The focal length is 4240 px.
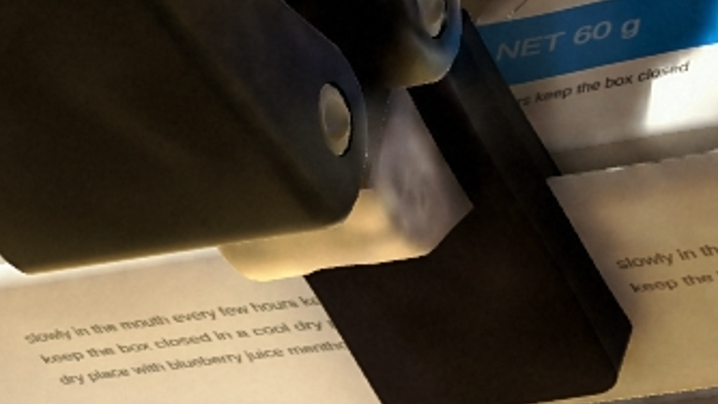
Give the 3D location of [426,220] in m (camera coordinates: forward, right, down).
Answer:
(0.325, 0.005, 0.001)

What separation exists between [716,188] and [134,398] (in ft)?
0.219

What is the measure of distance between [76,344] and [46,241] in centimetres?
6.5

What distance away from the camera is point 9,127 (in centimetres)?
29.6

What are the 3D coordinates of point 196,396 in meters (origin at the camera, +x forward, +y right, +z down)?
(0.372, -0.014, 0.017)

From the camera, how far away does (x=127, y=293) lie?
362 mm

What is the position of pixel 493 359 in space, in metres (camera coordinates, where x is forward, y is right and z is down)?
(0.346, 0.011, 0.013)

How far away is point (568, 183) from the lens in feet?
1.102

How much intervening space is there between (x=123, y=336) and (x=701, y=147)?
2.38 inches

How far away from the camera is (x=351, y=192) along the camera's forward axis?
302 mm

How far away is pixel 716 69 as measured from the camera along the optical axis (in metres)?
0.333

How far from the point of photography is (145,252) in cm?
30.5

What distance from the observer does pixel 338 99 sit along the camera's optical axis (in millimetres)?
302

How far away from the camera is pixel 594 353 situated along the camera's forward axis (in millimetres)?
343

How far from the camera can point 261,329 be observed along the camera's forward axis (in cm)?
36.2
